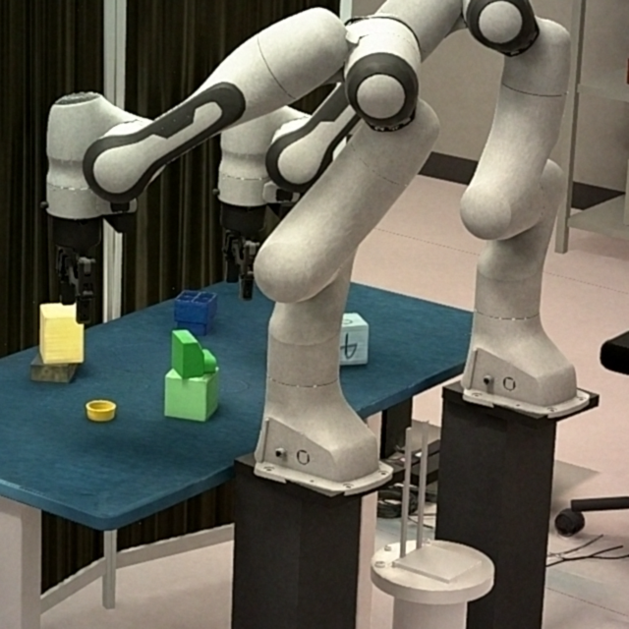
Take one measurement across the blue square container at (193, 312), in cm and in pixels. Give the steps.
True size ≈ 7.6 cm
Edge pixels: (174, 311), (215, 315)
Size in pixels = √((215 - 174)² + (315 - 311)²) = 41 px
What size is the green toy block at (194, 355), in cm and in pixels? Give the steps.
True size ≈ 6.6 cm
Edge pixels: (194, 338), (194, 378)
Size in pixels = 378 - 338 = 40 px
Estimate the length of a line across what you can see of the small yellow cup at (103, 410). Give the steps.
True size ≈ 4.2 cm
Edge pixels: (87, 410), (113, 410)
Size in pixels = 113 - 87 = 26 px
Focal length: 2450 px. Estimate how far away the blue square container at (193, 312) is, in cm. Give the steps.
Distance = focal length · true size / size in pixels = 2450 · 7.6 / 41 = 454.1 cm
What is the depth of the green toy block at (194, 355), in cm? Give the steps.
Distance = focal length · true size / size in pixels = 2450 · 6.6 / 40 = 404.2 cm
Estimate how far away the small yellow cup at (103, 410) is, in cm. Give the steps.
Distance = focal length · true size / size in pixels = 2450 · 4.2 / 26 = 395.8 cm
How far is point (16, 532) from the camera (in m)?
3.848
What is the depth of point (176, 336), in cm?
397.0
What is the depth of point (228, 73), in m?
3.500
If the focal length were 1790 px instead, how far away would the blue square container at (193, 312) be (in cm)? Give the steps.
Distance = focal length · true size / size in pixels = 1790 · 7.6 / 41 = 331.8 cm
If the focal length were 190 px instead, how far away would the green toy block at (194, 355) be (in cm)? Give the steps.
Distance = focal length · true size / size in pixels = 190 · 6.6 / 40 = 31.4 cm
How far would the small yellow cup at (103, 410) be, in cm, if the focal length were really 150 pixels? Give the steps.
Distance = focal length · true size / size in pixels = 150 · 4.2 / 26 = 24.2 cm
